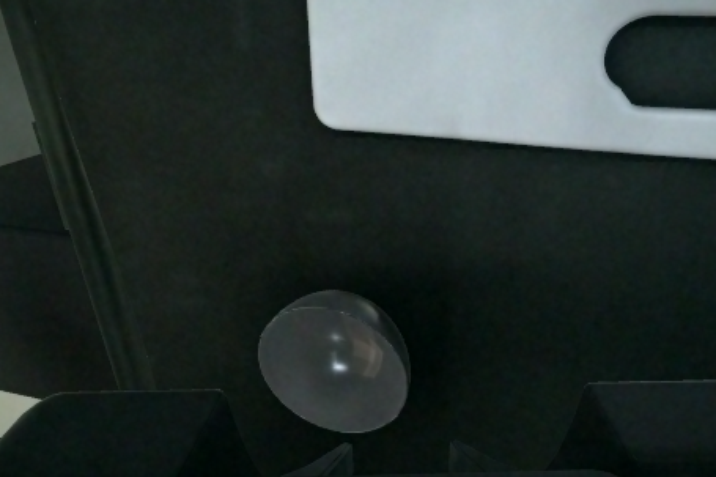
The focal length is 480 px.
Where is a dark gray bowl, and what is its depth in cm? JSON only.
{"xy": [331, 372], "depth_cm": 22.0}
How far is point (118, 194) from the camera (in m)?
0.219
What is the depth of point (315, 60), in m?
0.166
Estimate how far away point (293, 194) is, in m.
0.198
